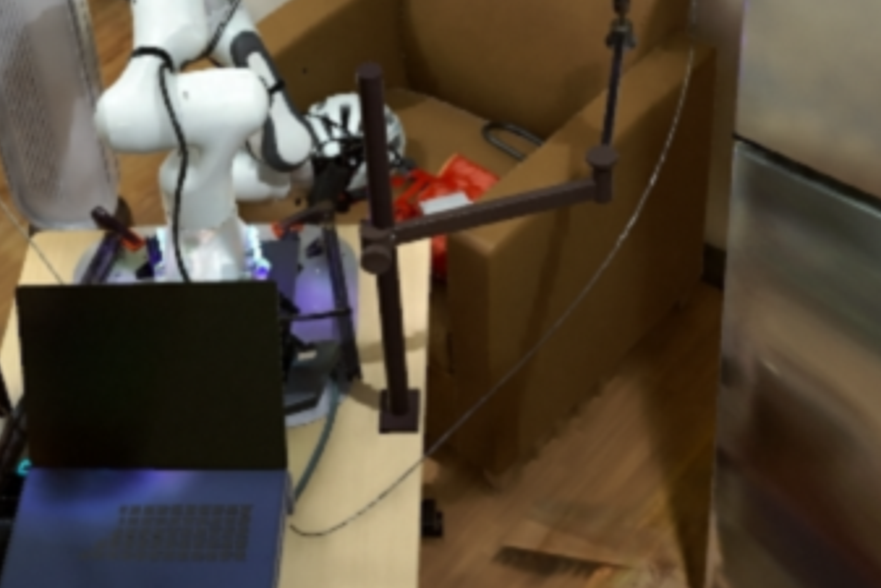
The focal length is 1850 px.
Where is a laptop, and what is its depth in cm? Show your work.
Position in the image: (152, 411)
Edges: (21, 466), (287, 466)
Size in pixels = 287 − 21 = 266 px
Physical size ≈ 37.6 cm
Distance from the camera = focal length × physical size / size in pixels = 1850 × 37.6 / 266 = 261.5 cm
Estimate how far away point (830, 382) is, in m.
2.663
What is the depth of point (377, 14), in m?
3.718
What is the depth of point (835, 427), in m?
2.710
